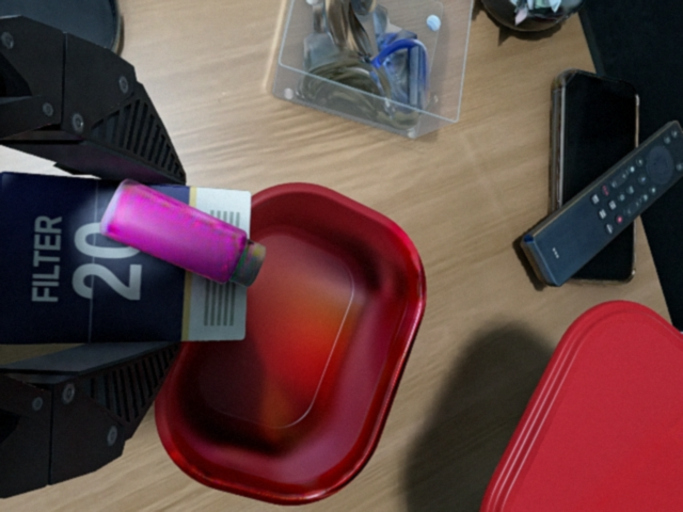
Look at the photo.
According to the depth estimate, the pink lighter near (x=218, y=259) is 18.5 cm from the camera.
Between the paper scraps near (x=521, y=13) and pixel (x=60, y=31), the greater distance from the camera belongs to the paper scraps near (x=521, y=13).
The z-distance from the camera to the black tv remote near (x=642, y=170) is 40.1 cm.
